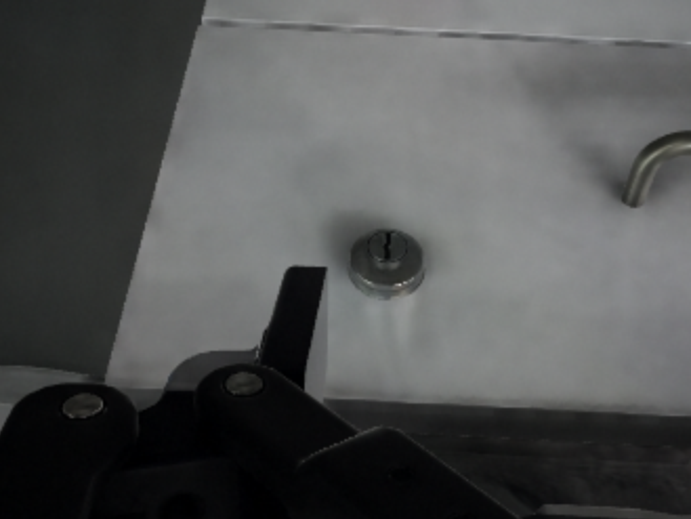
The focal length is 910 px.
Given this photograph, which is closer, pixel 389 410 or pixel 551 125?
pixel 389 410

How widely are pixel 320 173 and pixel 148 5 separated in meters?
0.34

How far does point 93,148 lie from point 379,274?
29.3 cm

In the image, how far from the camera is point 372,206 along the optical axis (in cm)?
29.0

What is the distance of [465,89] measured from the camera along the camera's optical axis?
325 millimetres

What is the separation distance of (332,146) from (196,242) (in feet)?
0.19

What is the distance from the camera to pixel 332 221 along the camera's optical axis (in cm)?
28.6

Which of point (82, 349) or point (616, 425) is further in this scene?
point (82, 349)

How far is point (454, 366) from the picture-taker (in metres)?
0.25

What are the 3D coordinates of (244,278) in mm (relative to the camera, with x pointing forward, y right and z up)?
(273, -30, -6)

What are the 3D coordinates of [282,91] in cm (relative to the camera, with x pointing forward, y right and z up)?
(32.4, -2.2, 5.9)

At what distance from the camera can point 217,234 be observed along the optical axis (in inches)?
11.17

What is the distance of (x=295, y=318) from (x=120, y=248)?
34.6 centimetres

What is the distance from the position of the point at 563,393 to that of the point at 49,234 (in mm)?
309

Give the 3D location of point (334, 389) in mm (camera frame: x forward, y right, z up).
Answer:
(249, -3, -35)

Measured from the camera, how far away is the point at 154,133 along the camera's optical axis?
519 millimetres

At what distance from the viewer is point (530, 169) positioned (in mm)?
300

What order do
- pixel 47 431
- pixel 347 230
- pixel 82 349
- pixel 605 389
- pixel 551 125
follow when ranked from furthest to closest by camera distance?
1. pixel 82 349
2. pixel 551 125
3. pixel 347 230
4. pixel 605 389
5. pixel 47 431

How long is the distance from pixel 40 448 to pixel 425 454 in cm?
4.2

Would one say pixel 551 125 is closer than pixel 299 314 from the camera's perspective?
No

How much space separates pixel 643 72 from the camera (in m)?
0.33

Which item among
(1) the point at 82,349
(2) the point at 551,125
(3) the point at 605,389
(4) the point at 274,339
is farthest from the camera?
(1) the point at 82,349

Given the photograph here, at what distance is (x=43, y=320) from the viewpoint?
0.43m
